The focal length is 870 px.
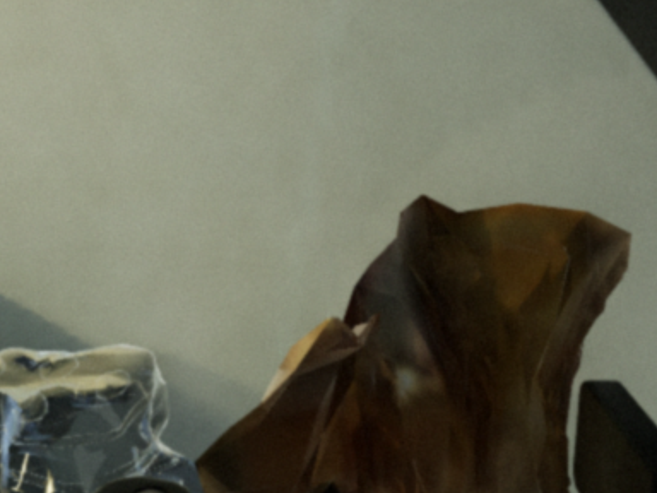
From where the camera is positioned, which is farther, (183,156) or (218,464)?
(183,156)

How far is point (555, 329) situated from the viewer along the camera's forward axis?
0.156 metres

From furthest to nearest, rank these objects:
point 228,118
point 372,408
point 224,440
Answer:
point 228,118, point 372,408, point 224,440

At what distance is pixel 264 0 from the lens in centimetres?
23.2

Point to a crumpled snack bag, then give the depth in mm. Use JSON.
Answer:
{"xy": [462, 404], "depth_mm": 147}

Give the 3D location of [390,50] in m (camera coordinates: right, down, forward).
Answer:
(0.016, -0.052, 0.229)

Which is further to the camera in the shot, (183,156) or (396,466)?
(183,156)

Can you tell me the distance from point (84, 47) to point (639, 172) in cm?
15.5

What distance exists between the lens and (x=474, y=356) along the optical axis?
149 mm

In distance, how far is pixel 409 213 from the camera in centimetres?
15.0

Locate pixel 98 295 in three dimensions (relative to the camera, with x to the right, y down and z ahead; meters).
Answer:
(-0.069, 0.015, 0.260)

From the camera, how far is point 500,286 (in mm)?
151

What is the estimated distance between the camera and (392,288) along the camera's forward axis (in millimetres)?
143

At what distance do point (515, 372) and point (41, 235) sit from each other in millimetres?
162

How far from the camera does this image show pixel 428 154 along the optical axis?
0.763 feet

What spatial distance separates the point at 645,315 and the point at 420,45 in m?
0.093

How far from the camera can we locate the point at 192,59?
239mm

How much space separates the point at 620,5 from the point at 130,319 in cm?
78.8
